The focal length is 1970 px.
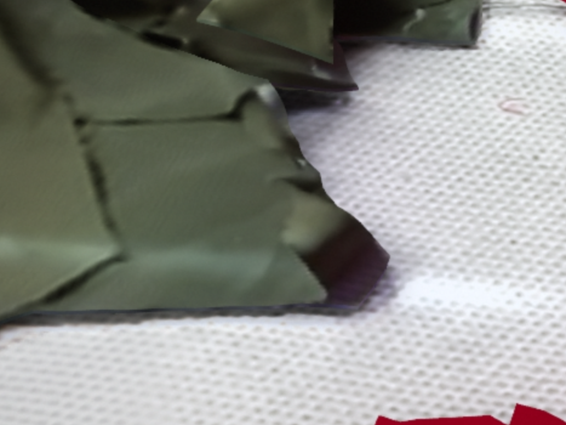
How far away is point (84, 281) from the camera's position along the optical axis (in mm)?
458

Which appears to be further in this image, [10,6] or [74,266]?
[10,6]

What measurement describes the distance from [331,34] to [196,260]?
0.092 meters

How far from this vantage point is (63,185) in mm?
483

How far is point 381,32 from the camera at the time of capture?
547mm

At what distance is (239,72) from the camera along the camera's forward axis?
0.514 metres

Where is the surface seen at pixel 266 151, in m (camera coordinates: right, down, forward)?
(-0.004, -0.015, 0.494)

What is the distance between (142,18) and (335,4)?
54mm

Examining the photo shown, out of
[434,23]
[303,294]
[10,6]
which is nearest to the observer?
[303,294]

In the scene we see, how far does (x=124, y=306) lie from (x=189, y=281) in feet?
0.055

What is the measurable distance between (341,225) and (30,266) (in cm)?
7.4

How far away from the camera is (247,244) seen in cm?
46.5

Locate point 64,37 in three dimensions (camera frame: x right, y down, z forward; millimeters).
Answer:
(-57, -46, 518)

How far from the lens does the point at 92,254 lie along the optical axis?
46.6 centimetres

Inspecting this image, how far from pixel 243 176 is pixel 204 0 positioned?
8.5 cm

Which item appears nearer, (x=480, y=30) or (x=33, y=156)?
(x=33, y=156)

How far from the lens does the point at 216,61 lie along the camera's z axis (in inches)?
20.76

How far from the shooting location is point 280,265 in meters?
0.458

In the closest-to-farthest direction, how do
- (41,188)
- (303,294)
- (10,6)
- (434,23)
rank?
(303,294)
(41,188)
(10,6)
(434,23)

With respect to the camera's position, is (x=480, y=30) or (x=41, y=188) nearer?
(x=41, y=188)

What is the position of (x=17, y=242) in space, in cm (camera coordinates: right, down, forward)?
(-6.3, 0.7, 46.9)

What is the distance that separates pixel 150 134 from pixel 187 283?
0.056 metres

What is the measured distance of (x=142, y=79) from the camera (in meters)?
0.511
